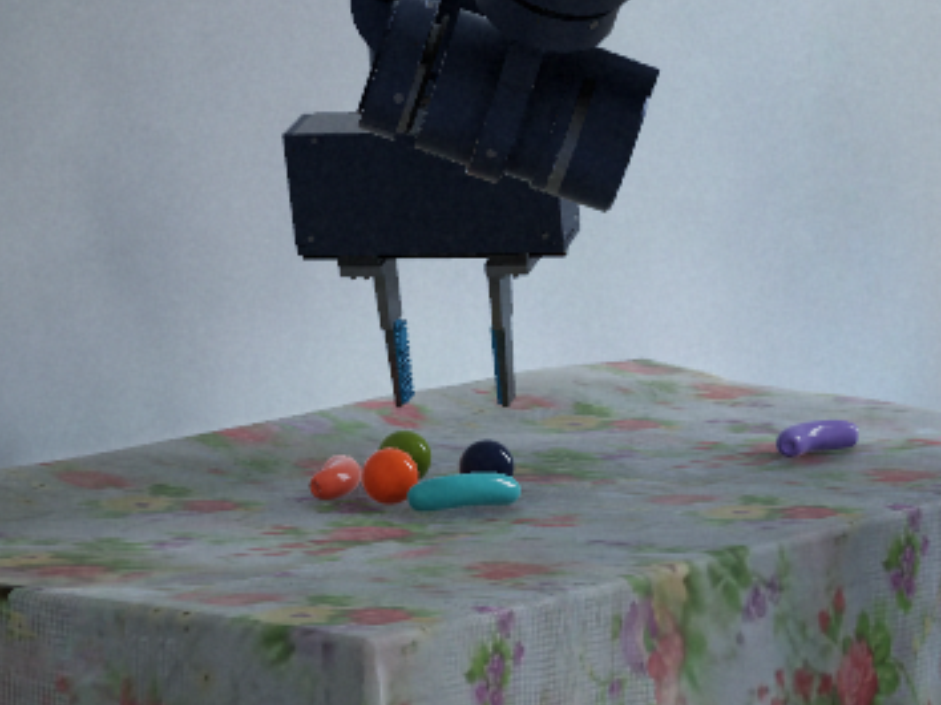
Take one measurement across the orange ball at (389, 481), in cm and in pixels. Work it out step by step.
Real size ≈ 3.3 cm
Edges: (389, 447), (389, 505)
Apparent size = 505 − 447 = 58 px
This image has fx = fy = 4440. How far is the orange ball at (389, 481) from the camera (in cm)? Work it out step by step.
Depth = focal length × real size / apparent size = 4440 × 3.3 / 58 = 252.6 cm
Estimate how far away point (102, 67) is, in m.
2.65
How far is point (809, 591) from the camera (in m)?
2.49
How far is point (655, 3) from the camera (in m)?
3.12
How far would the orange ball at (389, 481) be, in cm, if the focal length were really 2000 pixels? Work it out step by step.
Depth = focal length × real size / apparent size = 2000 × 3.3 / 58 = 113.8 cm
